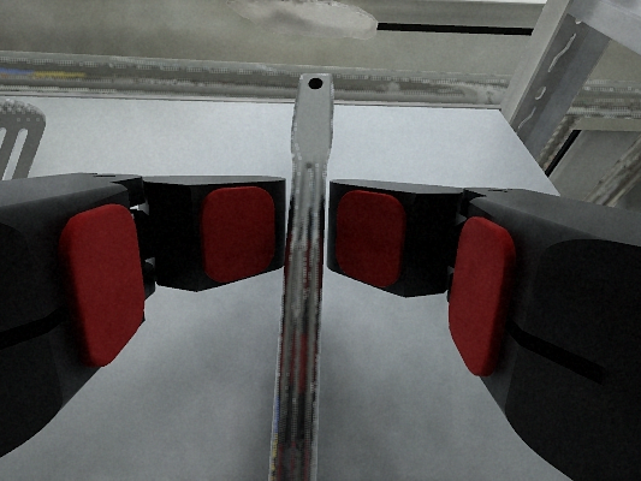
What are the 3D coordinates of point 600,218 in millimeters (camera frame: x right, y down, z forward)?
(55, -4, 62)

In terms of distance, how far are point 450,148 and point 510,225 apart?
0.207m

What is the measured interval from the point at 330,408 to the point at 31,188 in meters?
0.118

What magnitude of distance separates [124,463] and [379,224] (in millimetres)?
125

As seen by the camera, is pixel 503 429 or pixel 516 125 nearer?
pixel 503 429

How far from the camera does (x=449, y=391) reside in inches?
5.18

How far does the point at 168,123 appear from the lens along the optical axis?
26.3cm

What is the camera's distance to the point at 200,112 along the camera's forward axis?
275mm

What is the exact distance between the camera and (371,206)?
0.372 ft

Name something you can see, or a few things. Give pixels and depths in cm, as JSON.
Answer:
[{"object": "slotted turner", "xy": [21, 114], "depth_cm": 20.3}]

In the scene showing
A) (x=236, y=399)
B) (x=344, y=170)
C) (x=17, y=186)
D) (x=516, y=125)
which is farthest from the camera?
(x=516, y=125)

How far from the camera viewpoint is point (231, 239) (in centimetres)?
11.5

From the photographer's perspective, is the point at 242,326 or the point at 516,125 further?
the point at 516,125

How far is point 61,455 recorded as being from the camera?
116 mm

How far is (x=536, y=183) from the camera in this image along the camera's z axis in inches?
8.73

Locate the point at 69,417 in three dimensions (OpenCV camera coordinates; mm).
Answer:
(-97, 68, 124)

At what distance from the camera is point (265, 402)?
0.421 feet

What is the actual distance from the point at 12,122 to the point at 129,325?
0.210 m
